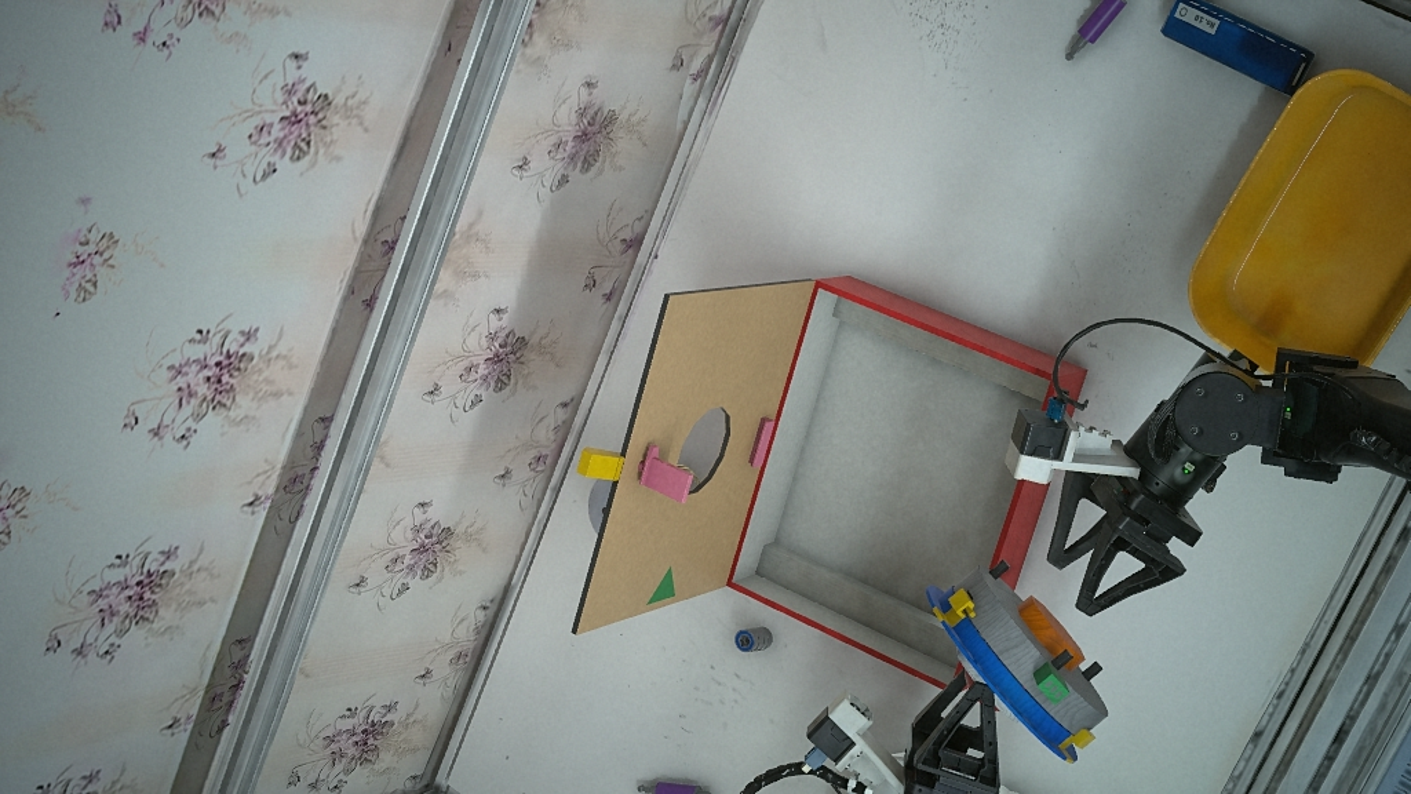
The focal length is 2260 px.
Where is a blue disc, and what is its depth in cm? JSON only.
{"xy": [1045, 724], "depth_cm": 169.8}
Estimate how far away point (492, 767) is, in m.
2.33
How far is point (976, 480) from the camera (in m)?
2.02
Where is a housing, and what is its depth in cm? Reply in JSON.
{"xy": [1005, 623], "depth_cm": 169.4}
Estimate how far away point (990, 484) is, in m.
2.01
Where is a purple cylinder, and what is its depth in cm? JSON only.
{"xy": [1097, 22], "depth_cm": 190.5}
